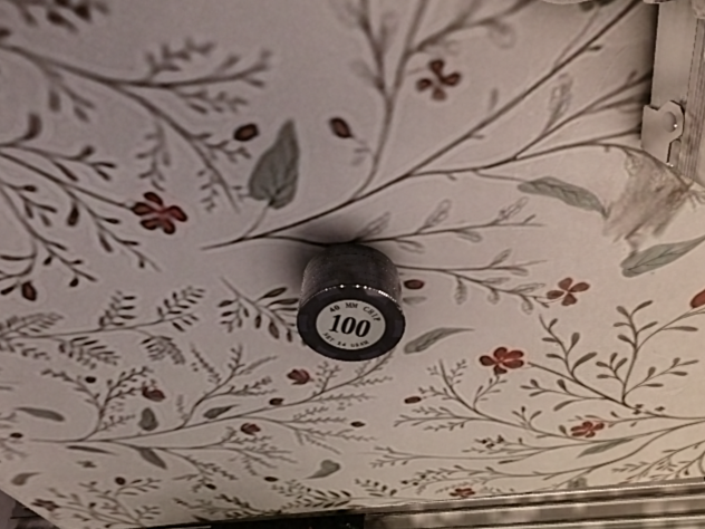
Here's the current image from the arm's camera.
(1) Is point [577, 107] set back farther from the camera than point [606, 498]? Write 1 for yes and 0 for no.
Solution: 0
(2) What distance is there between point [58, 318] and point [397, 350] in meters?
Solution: Approx. 0.158 meters.
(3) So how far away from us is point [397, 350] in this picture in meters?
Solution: Approx. 0.194 meters.
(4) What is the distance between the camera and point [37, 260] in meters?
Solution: Approx. 0.165 meters.
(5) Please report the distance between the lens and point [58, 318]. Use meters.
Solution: Approx. 0.186 meters.
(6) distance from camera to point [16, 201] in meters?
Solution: Approx. 0.148 meters.
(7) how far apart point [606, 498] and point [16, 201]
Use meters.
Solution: Approx. 0.370 meters.
